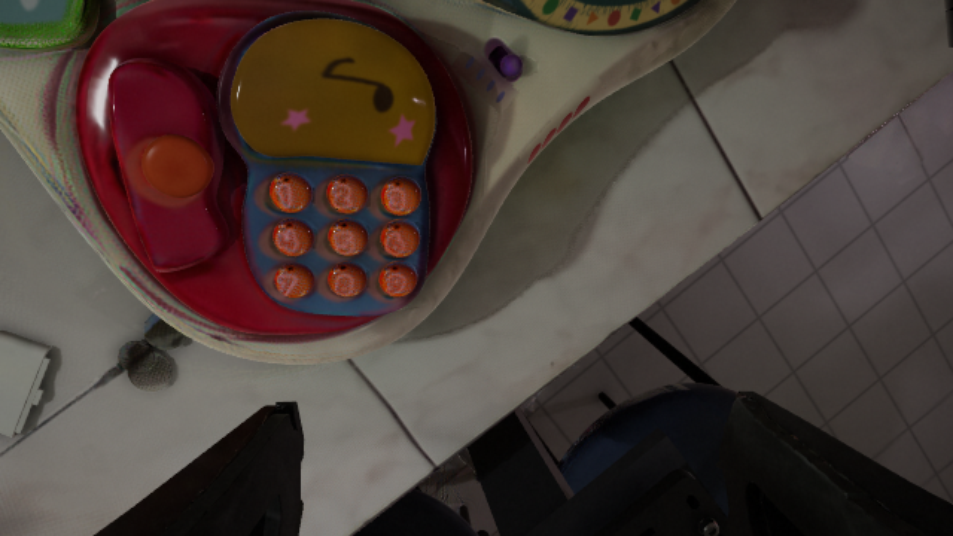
1. Work out how far the gripper fingertips are from the grey disc at (x=139, y=362).
300 mm in a straight line.
2. How much space is there between your fingertips and point (x=174, y=304)?
My estimate: 222 mm.
3. Is the gap between the fingertips and point (x=341, y=206) smaller than 300 mm? (yes/no)
yes
4. How deep is point (x=118, y=362) relative to the fingertips, in the gripper's pointing direction?
188 mm along the approach axis.
5. Left or right: which way must the jaws travel to line up with point (x=118, y=362)?
Left!
